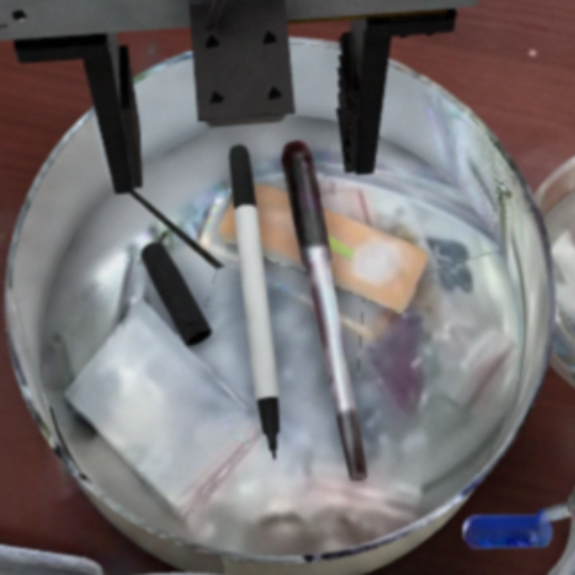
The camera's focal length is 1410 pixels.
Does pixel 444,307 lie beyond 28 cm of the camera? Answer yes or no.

Yes

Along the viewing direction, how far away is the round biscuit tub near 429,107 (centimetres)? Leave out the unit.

57

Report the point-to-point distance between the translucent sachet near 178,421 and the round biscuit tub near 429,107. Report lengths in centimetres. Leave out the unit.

16

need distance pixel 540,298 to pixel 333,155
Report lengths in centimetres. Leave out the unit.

12

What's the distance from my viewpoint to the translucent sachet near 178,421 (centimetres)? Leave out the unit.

57

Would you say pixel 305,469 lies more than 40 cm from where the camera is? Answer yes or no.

Yes

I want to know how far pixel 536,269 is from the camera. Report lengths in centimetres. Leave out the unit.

55

